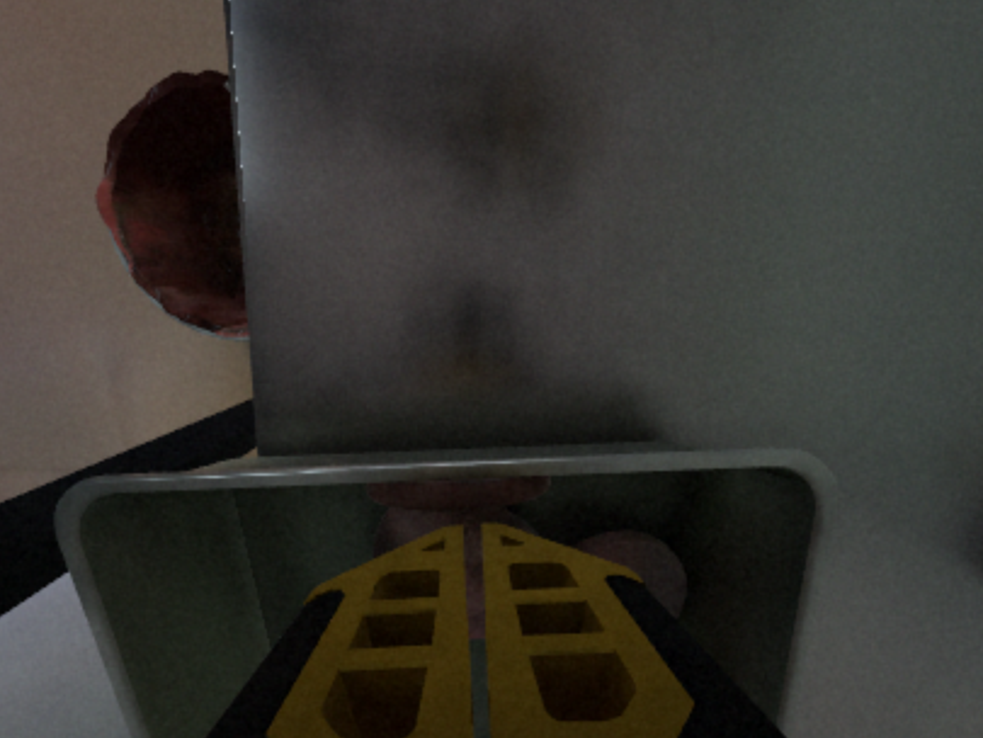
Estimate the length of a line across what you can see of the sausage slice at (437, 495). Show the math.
True size ≈ 4.8 cm
Edges: (371, 498), (545, 491)
Size in the image = √((545 − 371)² + (498 − 491)²) = 174 px
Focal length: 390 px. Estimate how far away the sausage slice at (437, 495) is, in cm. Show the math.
Distance from the camera = focal length × true size ÷ size in the image = 390 × 4.8 ÷ 174 = 10.8 cm
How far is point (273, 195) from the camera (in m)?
0.133
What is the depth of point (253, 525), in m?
0.161
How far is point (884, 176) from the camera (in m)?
0.134
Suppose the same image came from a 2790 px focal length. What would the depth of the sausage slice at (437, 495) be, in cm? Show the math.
Distance from the camera = focal length × true size ÷ size in the image = 2790 × 4.8 ÷ 174 = 77.0 cm
